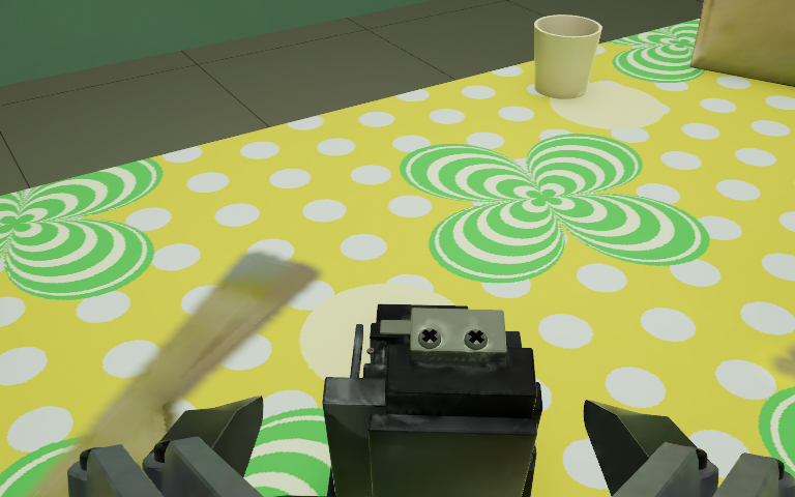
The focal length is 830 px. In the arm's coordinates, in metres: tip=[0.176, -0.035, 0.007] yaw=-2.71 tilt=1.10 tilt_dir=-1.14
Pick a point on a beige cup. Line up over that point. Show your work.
Beige cup: pixel (558, 54)
Where the gripper would land: (422, 414)
Offset right in the image ≈ 0.104 m
Offset up in the image ≈ 0.415 m
Image right, in the arm's axes = (cos(yaw), sin(yaw)) = (cos(-2.71), sin(-2.71)) = (-0.908, -0.418)
Image up, in the arm's axes = (-sin(yaw), cos(yaw)) = (0.418, -0.908)
Move = offset right × image right + offset up × image up = 0.104 × (-0.908, -0.418) + 0.415 × (0.418, -0.908) = (0.079, -0.420) m
Target = tip + move = (0.176, -0.035) + (0.079, -0.420) = (0.255, -0.455) m
Distance to move = √(0.079² + (-0.420)²) = 0.427 m
Lined up before moving (within 0.02 m)? 0.427 ≥ 0.02, so no
